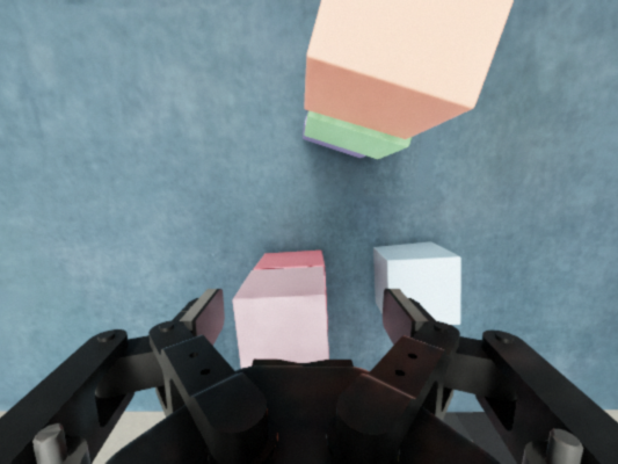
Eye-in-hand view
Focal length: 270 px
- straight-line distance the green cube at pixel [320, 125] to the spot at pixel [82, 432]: 188 millimetres
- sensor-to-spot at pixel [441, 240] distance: 335 millimetres
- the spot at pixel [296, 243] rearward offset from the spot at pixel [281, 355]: 125 millimetres
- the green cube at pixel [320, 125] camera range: 192 millimetres
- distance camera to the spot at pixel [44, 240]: 329 millimetres
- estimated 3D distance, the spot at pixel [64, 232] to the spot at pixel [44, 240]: 29 millimetres
